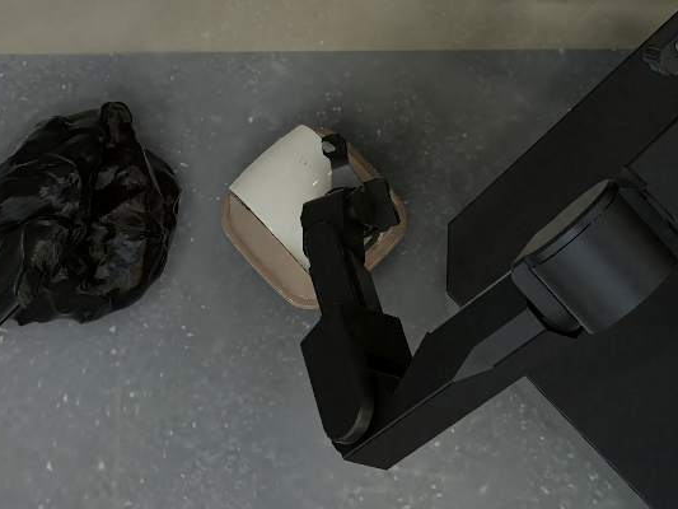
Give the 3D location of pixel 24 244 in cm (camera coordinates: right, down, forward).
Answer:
(-41.1, -1.2, 226.6)

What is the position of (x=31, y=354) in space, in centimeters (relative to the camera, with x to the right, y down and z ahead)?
(-43.3, 14.0, 243.8)

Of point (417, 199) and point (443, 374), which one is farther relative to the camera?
point (417, 199)

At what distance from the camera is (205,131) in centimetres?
246.9

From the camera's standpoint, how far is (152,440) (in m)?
2.406

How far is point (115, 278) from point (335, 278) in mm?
407

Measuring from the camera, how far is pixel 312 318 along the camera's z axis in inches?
95.13

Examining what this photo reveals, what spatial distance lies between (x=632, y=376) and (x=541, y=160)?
292 mm

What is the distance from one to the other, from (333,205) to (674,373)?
1.536ft

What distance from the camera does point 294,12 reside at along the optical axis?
248.7 centimetres

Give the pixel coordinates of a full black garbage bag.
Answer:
(92, 248)

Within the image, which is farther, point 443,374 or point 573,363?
point 573,363

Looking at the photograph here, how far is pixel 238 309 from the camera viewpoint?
95.51 inches

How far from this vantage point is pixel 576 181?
2.172 m

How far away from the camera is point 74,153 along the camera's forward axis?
2.307 metres

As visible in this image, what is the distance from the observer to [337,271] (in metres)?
2.065

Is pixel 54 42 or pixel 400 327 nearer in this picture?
pixel 400 327

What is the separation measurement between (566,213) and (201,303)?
806mm
